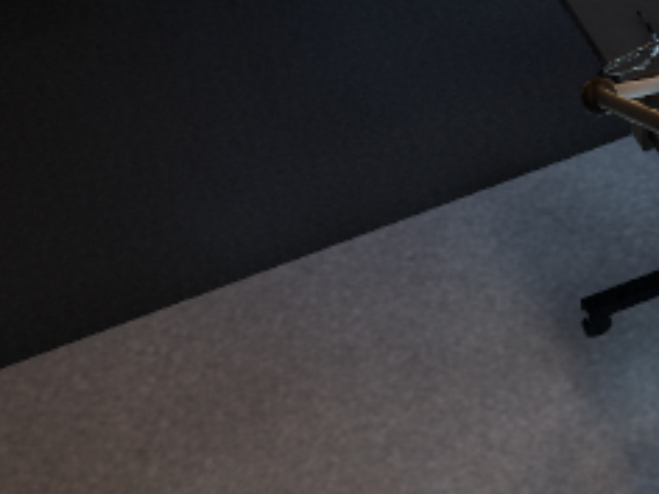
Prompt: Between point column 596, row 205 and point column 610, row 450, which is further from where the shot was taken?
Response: point column 596, row 205

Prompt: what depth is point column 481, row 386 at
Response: about 2.92 m

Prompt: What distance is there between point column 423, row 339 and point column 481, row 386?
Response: about 0.20 m

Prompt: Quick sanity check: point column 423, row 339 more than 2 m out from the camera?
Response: yes

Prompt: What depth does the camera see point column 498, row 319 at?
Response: about 3.03 m

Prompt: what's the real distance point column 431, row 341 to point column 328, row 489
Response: about 0.44 m

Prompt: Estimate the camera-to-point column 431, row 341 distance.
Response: about 3.02 m

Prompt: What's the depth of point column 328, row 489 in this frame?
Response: about 2.83 m

